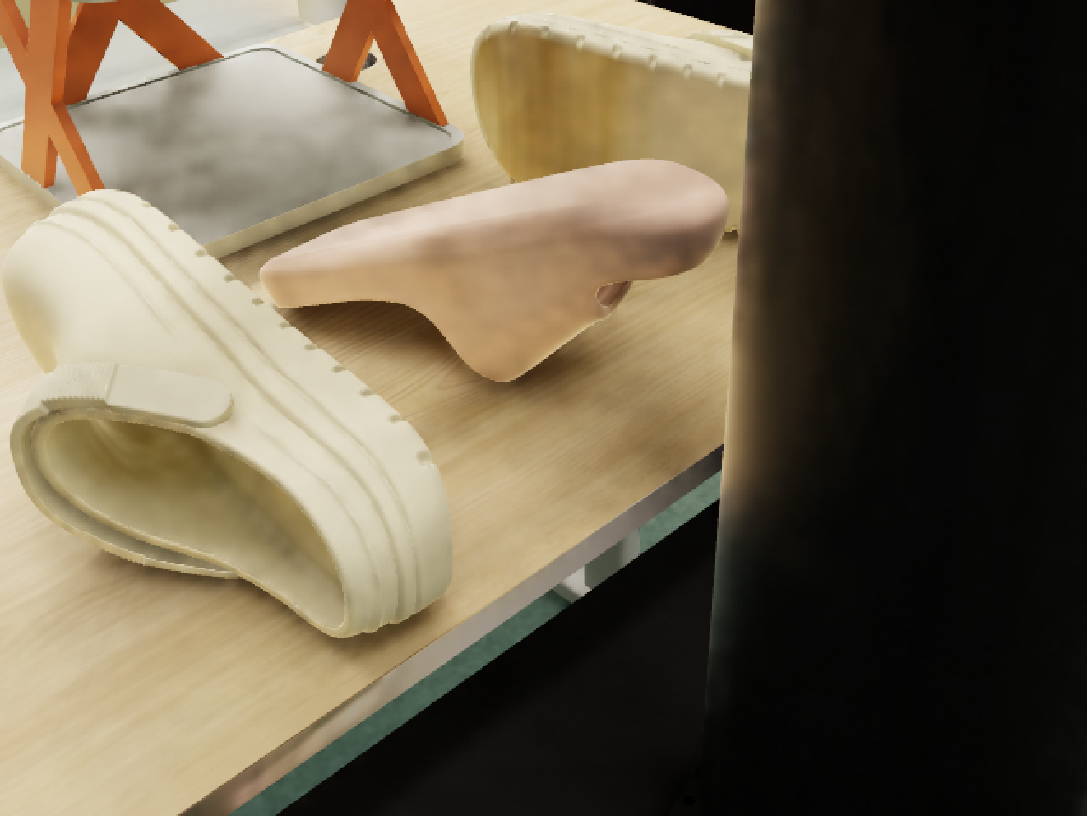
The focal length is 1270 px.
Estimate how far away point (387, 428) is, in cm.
46.3
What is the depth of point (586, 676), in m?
0.783
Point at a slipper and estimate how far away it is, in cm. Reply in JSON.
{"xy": [507, 245], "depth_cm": 55.8}
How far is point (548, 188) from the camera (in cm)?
60.5
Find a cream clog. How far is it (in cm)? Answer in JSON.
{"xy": [153, 352], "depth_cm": 49.7}
